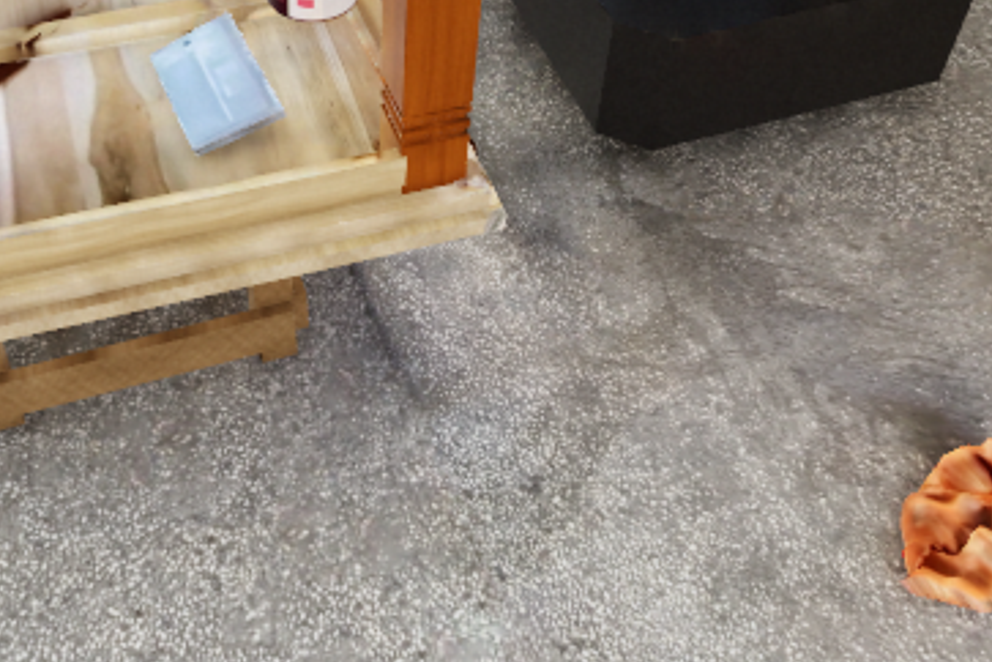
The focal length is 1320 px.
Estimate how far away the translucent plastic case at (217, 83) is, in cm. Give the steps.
Physical size ≈ 10.5 cm
Endpoints: (172, 106), (256, 64)
Size in pixels = √((256 - 172)² + (106 - 64)²) = 94 px
Distance from the camera = focal length · physical size / size in pixels = 1320 · 10.5 / 94 = 147.4 cm
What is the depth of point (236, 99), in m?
1.448
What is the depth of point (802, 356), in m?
1.724
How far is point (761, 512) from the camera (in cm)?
157.1
